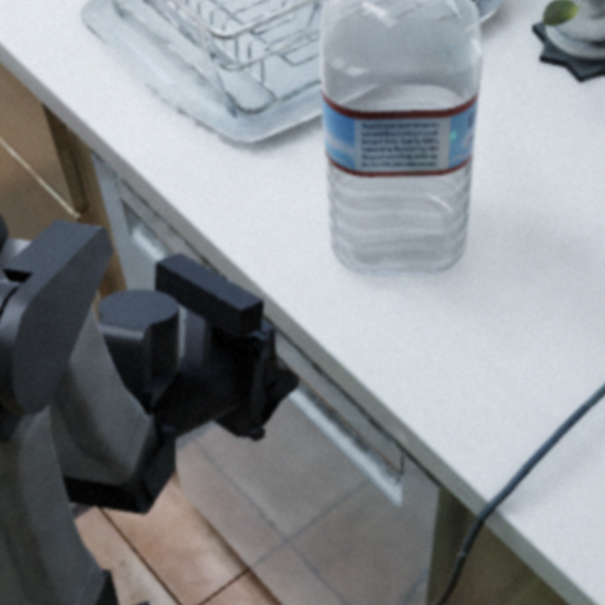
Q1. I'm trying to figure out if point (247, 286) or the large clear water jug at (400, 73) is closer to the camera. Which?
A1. The large clear water jug at (400, 73)

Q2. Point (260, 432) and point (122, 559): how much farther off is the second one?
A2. 1.022 m

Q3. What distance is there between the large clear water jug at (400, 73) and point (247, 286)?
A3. 0.296 m

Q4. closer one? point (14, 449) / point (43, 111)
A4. Point (14, 449)

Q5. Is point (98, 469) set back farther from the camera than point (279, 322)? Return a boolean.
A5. False

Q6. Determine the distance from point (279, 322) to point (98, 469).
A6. 0.369 m

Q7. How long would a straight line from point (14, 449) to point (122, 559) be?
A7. 1.427 m

